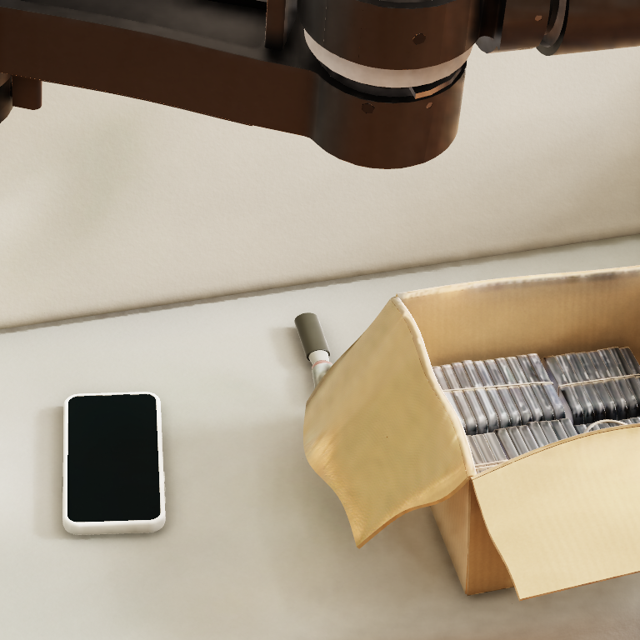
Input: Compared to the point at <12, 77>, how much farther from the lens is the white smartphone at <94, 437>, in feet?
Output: 2.1 ft
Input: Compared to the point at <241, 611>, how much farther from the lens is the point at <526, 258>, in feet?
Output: 1.3 ft
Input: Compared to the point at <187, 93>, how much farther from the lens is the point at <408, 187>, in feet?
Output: 2.9 ft
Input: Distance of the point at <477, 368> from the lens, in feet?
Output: 6.7 ft
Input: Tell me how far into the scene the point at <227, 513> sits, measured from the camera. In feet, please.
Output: 6.5 ft
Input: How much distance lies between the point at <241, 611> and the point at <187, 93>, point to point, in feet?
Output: 2.1 ft
